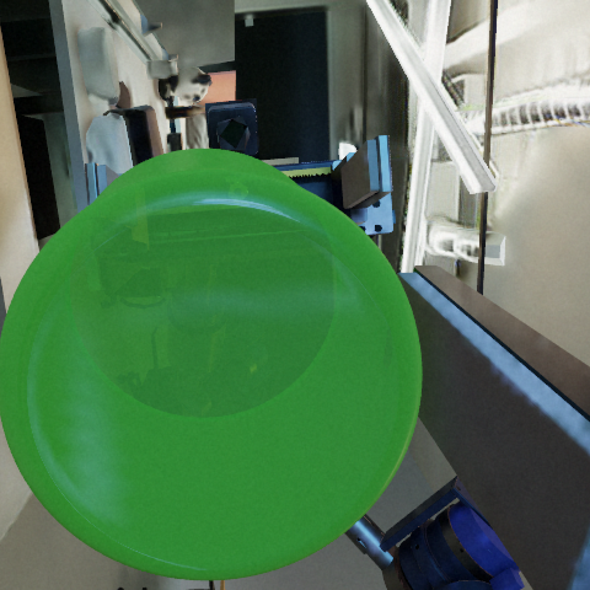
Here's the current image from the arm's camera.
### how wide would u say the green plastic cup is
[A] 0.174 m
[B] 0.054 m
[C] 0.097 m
[B]

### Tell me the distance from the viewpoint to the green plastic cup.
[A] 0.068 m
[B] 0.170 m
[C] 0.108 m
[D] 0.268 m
[A]

